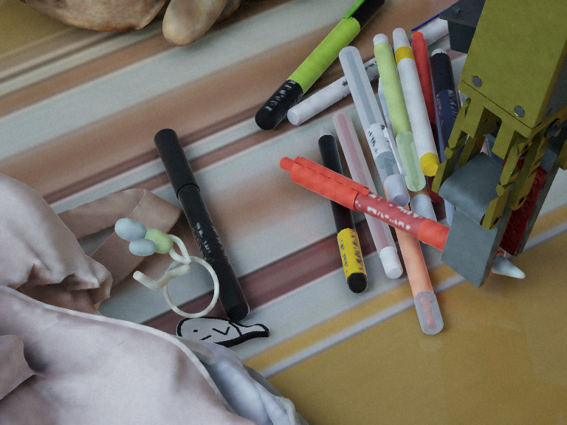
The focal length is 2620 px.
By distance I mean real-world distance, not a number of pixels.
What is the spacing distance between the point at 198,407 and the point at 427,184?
0.248 m

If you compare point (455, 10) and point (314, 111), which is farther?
point (314, 111)

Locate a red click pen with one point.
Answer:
(341, 195)

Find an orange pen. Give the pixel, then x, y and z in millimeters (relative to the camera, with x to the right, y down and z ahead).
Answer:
(413, 249), at (62, 17, 1245)

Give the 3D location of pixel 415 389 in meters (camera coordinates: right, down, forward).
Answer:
(0.059, 0.079, 1.176)

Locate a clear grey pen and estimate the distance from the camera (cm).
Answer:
(370, 123), 131.3 cm

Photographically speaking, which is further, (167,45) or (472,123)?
(167,45)

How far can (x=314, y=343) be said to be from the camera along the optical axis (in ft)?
3.946

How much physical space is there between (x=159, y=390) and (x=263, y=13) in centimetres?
39.6

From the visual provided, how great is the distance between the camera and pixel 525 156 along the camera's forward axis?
1146 millimetres

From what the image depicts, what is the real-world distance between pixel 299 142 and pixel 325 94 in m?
0.034

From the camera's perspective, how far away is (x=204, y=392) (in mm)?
1096

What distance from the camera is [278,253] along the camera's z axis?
49.55 inches

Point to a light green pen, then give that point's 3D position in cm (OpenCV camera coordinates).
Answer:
[399, 122], at (5.8, -4.5, 131.6)

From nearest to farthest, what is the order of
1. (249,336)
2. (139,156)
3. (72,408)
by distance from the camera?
(72,408), (249,336), (139,156)

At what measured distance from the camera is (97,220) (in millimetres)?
1271

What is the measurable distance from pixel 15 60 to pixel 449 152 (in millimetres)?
338

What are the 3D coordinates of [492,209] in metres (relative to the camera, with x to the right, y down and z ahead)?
(0.091, -0.001, 1.142)

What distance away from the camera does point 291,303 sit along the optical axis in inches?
48.30

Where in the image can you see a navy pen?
(439, 63)

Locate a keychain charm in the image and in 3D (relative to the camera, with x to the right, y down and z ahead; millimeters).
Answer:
(148, 241), at (-62, 13, 1189)

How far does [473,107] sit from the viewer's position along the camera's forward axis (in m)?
1.119

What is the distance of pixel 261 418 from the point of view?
43.53 inches
